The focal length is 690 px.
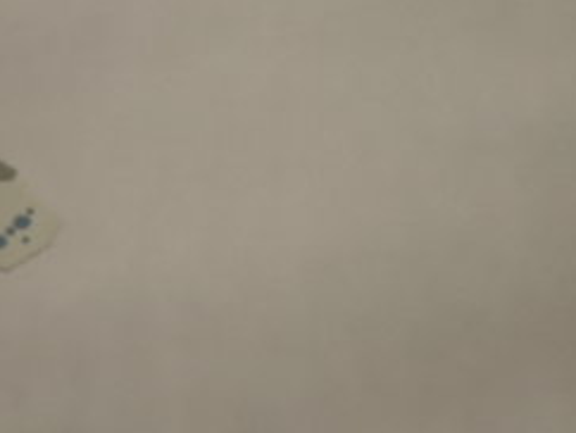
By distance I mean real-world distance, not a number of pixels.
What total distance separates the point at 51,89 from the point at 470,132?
12.3 centimetres

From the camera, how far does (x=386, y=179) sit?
0.197 meters

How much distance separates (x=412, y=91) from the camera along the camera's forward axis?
0.220 m

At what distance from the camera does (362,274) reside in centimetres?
17.6

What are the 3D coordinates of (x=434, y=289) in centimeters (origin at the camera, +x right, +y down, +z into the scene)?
(3.5, 1.8, 17.8)

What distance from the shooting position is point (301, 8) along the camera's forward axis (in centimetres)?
23.5

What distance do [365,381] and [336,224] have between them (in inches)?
1.71

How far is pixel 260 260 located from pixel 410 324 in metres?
0.039

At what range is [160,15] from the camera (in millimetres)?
221

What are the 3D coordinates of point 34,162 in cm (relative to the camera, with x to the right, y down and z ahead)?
(-6.8, -1.4, 17.7)

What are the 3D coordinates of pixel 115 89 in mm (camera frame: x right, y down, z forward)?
(-51, -37, 198)

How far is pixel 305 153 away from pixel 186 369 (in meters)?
0.074

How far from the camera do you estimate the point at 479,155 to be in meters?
0.209

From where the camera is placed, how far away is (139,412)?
14.3 centimetres

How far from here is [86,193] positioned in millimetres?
174

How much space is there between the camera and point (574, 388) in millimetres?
169
